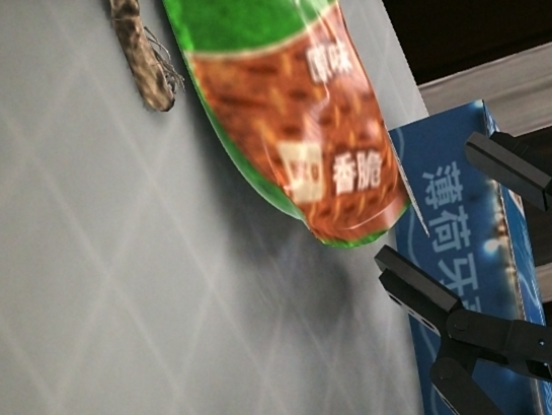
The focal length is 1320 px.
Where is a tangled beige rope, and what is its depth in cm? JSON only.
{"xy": [126, 11], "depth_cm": 37.2}
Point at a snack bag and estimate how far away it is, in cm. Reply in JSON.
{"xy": [341, 184], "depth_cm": 43.0}
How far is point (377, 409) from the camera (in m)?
0.50
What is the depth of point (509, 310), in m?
0.56
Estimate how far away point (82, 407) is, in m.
0.30
